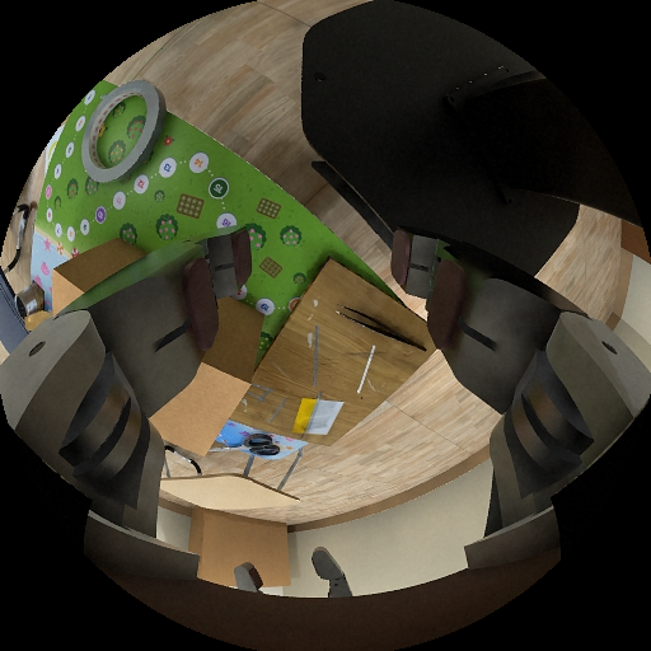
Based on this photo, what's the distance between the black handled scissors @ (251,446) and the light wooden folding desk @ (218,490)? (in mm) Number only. 507
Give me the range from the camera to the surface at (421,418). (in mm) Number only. 938
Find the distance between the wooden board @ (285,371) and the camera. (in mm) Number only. 274
